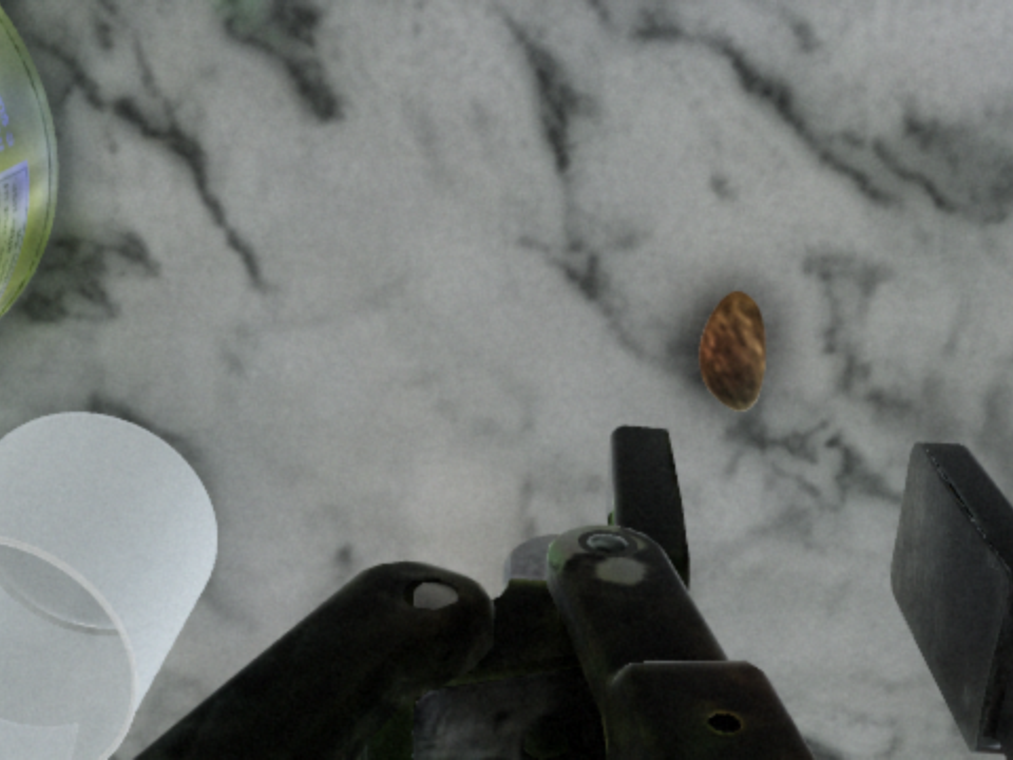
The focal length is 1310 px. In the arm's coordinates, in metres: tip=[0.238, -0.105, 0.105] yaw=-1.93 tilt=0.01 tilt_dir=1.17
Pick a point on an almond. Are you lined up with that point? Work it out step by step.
Almond: at (724, 381)
Going straight down, the gripper lands at: (727, 359)
Offset right in the image: about 0.000 m
Offset up in the image: about -0.004 m
Image right, in the arm's axes = (cos(yaw), sin(yaw)) = (cos(-1.93), sin(-1.93)) = (-0.352, -0.936)
Image up, in the arm's axes = (-sin(yaw), cos(yaw)) = (0.936, -0.352)
Move = offset right * image right + offset up * image up = 0.000 * (-0.352, -0.936) + (-0.004) * (0.936, -0.352) = (-0.004, 0.001) m
Target = tip + move = (0.238, -0.105) + (-0.004, 0.001) = (0.234, -0.104) m
Distance to move = sqrt((-0.004)^2 + 0.001^2) = 0.004 m
Lined up (within 0.02 m)? 0.004 < 0.02, so yes
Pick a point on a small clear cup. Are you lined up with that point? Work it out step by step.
Small clear cup: at (93, 554)
Going straight down, the gripper lands at: (727, 359)
Offset right in the image: about -0.098 m
Offset up in the image: about -0.025 m
Image right, in the arm's axes = (cos(yaw), sin(yaw)) = (cos(-1.93), sin(-1.93)) = (-0.352, -0.936)
Image up, in the arm's axes = (-sin(yaw), cos(yaw)) = (0.936, -0.352)
Move = offset right * image right + offset up * image up = -0.098 * (-0.352, -0.936) + (-0.025) * (0.936, -0.352) = (0.011, 0.101) m
Target = tip + move = (0.238, -0.105) + (0.011, 0.101) = (0.249, -0.004) m
Distance to move = sqrt(0.011^2 + 0.101^2) = 0.102 m
Lined up (within 0.02 m)? 0.102 >= 0.02, so no
